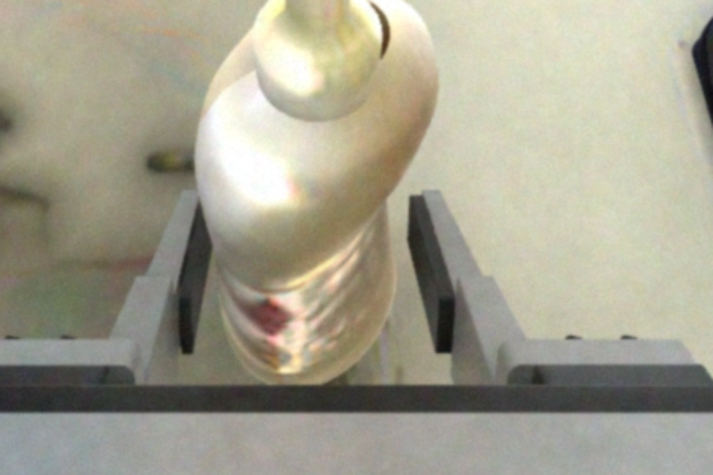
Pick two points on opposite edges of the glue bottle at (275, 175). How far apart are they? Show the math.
Physical size ≈ 3.6 cm
Endpoints: (194, 158), (386, 200)
Size in pixels = sqrt((386 - 194)^2 + (200 - 158)^2) = 197 px
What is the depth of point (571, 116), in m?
0.291
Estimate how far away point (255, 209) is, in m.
0.155
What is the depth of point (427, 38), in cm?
15.8
